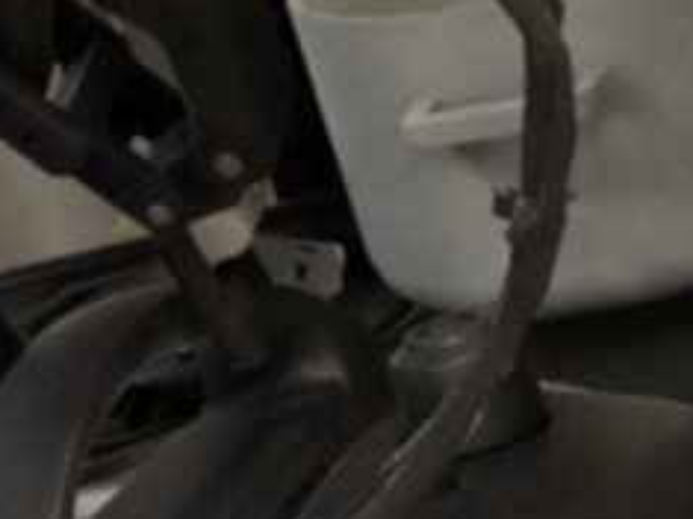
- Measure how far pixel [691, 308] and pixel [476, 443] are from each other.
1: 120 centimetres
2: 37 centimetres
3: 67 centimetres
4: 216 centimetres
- 3
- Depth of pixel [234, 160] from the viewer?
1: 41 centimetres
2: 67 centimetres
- 2
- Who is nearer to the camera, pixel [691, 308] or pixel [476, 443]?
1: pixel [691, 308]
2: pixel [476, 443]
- 2
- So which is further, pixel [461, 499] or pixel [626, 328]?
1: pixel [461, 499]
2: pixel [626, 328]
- 2
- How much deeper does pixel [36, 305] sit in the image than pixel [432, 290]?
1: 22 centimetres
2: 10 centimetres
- 1
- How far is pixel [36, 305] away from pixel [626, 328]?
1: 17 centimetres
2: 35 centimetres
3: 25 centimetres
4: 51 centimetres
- 2
